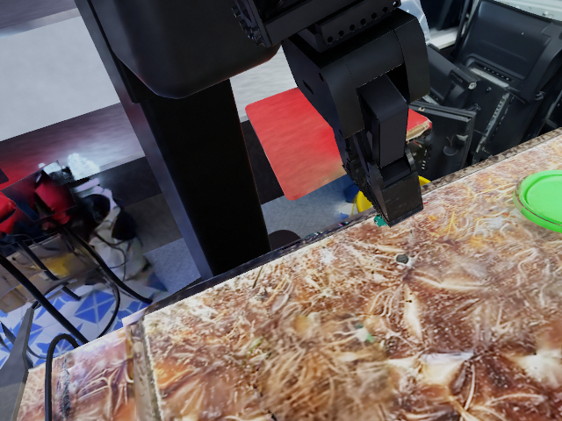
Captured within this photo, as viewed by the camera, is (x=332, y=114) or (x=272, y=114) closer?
(x=332, y=114)

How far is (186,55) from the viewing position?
1.371 feet

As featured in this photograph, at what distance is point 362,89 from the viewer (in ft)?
0.75

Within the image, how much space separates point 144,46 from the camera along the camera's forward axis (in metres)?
0.40

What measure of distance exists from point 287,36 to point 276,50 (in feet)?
0.99

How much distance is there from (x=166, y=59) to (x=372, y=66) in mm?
269

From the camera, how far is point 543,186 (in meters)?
0.37

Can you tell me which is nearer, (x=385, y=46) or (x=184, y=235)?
(x=385, y=46)

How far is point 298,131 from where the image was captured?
3.563ft

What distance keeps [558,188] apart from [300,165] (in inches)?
25.95

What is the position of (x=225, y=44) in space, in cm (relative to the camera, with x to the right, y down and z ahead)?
(-5.8, -17.4, 43.6)

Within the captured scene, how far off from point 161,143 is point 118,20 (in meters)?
0.27

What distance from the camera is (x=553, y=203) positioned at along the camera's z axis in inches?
13.98

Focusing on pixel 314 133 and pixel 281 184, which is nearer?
pixel 281 184

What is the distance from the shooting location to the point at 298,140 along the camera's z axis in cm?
105.7

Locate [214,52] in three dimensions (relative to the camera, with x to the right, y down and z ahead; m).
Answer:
(-0.069, -0.165, 0.434)

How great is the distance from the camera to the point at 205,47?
425 millimetres

